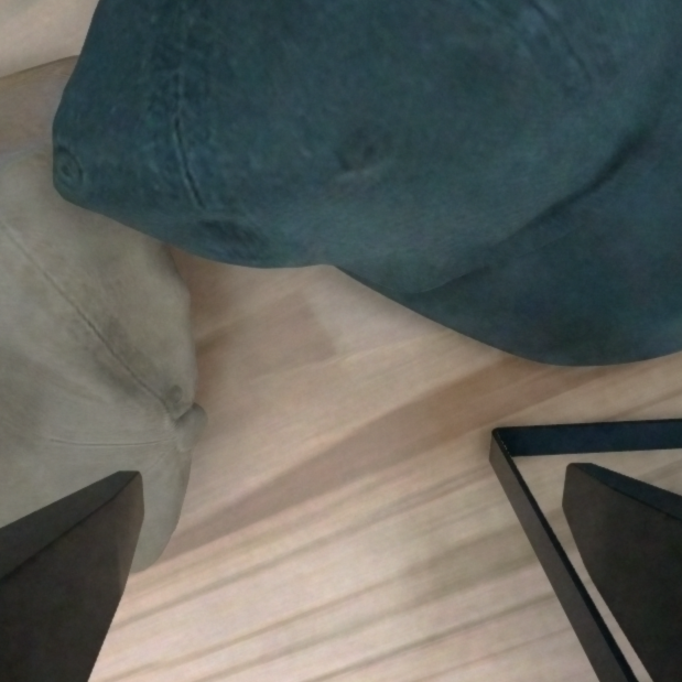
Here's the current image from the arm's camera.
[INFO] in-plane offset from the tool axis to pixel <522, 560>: Right: 10 centimetres, down: 12 centimetres
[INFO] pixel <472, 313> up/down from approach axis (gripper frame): Up: 2 centimetres
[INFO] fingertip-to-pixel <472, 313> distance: 10 centimetres
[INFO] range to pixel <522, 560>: 28 centimetres
